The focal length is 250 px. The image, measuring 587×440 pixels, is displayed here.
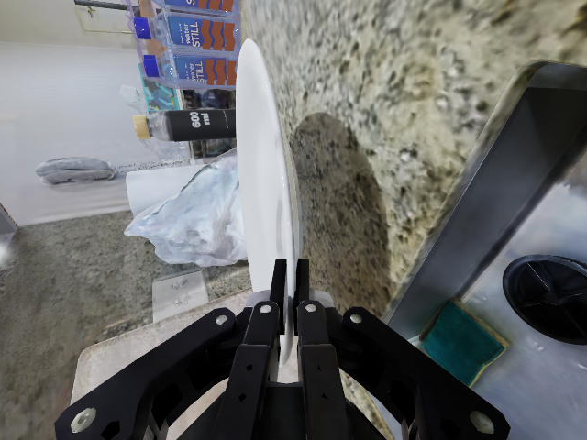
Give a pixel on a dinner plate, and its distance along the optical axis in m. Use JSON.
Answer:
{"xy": [279, 232], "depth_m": 0.221}

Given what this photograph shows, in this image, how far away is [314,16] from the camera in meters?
0.272

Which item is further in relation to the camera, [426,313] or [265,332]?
[426,313]

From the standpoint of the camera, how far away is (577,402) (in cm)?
25.1

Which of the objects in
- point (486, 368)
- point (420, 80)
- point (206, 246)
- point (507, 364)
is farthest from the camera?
point (206, 246)

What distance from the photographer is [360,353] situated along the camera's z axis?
0.108m

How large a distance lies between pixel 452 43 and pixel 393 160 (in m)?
0.083

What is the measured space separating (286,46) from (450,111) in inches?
10.64

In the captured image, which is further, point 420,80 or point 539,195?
point 539,195

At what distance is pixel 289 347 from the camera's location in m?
0.144

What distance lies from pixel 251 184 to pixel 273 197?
11.0 centimetres

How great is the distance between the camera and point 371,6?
20.0cm

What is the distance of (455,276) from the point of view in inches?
11.81

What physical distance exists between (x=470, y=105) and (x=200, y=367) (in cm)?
19.6

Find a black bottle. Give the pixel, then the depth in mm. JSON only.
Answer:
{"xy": [179, 131], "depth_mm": 568}

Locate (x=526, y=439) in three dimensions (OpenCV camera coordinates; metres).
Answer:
(0.280, 0.263, 0.300)

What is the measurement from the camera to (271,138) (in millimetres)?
212

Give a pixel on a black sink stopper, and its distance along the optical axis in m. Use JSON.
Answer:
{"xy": [580, 312], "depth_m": 0.225}

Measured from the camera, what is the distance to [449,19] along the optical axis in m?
0.148

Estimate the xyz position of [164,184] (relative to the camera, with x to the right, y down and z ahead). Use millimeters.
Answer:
(-317, -87, 631)
